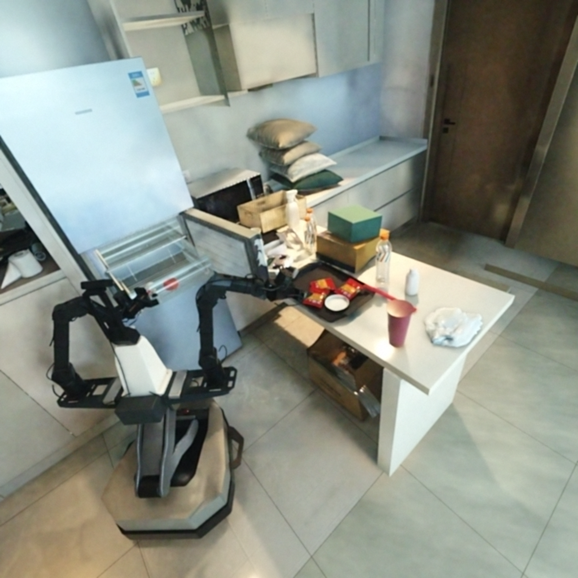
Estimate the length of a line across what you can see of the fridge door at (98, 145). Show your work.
True size ≈ 60.1 cm
Edge pixels: (24, 171), (164, 122)
Size in pixels = √((164 - 24)² + (171 - 122)²) = 148 px
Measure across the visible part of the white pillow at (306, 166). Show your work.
True size ≈ 41.3 cm
Edge pixels: (280, 174), (331, 160)
Size in pixels = √((331 - 280)² + (174 - 160)²) = 53 px
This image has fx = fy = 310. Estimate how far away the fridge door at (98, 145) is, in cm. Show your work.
Distance = focal length · true size / size in pixels = 310 · 60.1 / 148 = 125.9 cm
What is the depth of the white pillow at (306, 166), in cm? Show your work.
Distance = focal length · true size / size in pixels = 310 · 41.3 / 53 = 241.6 cm
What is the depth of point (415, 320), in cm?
124.5
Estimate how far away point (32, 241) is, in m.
1.624
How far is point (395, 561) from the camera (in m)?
1.320
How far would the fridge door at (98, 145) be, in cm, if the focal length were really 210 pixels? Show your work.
Distance = focal length · true size / size in pixels = 210 · 60.1 / 148 = 85.3 cm
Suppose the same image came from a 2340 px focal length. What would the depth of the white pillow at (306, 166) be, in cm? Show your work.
Distance = focal length · true size / size in pixels = 2340 · 41.3 / 53 = 1823.4 cm
